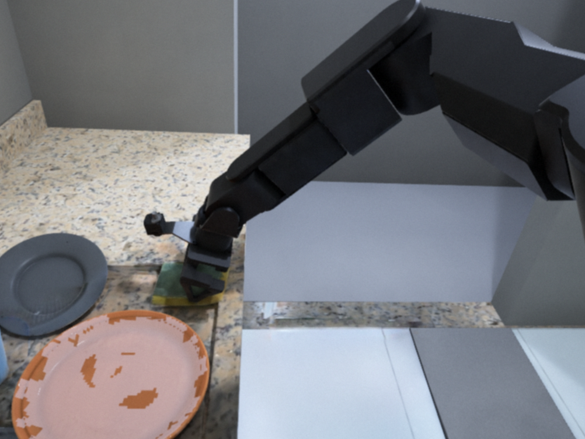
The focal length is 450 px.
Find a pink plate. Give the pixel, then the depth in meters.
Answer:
[106, 392], 0.599 meters

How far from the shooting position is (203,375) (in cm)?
61.6

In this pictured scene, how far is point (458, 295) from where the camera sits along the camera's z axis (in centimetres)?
214.1

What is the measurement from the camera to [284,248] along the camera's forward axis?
2.357m

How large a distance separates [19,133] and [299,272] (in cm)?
138.7

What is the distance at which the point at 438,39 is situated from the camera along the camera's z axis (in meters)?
0.447

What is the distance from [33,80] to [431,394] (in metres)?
1.660

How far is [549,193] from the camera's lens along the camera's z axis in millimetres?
317

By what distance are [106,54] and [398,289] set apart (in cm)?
159.9

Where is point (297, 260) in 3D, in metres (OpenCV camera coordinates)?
(0.023, 0.211, 2.278)

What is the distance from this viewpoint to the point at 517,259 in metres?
1.913

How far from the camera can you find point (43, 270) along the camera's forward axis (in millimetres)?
778

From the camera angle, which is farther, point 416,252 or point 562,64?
point 416,252

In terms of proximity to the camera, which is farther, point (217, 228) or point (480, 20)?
point (217, 228)

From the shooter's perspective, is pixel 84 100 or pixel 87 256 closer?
pixel 87 256

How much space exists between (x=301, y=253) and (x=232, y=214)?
1725 mm

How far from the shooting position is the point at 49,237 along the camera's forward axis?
807 millimetres

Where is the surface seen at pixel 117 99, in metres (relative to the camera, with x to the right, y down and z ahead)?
(-0.486, -0.334, 1.236)
